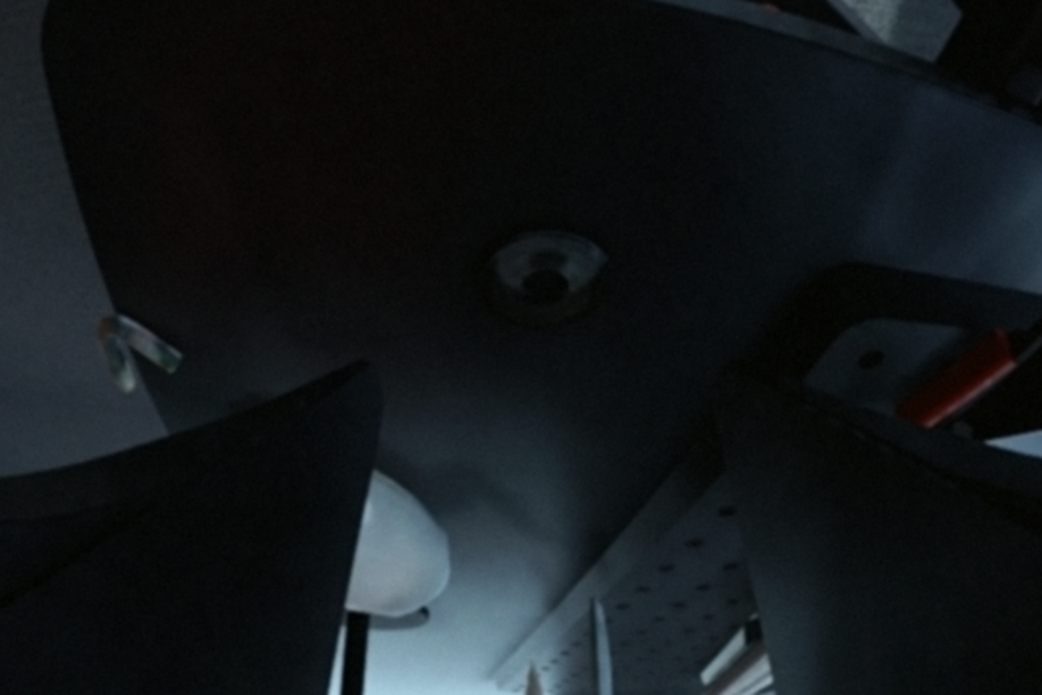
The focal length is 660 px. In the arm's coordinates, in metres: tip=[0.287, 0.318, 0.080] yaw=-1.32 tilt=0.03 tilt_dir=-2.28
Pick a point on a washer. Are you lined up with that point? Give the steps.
Washer: at (546, 311)
Where the gripper would land: (546, 292)
Gap right in the image ≈ 0.000 m
Gap up in the image ≈ -0.003 m
Image right, in the arm's axes = (cos(yaw), sin(yaw)) = (cos(-1.32), sin(-1.32)) = (0.248, -0.969)
Image up, in the arm's axes = (-sin(yaw), cos(yaw)) = (0.969, 0.248)
Move = gap right × image right + gap up × image up = 0.000 × (0.248, -0.969) + (-0.003) × (0.969, 0.248) = (-0.003, -0.001) m
Goal = tip + move = (0.287, 0.318) + (-0.003, -0.001) = (0.284, 0.317) m
Distance to move = √((-0.003)² + (-0.001)²) = 0.003 m
Lined up (within 0.02 m)? 0.003 < 0.02, so yes
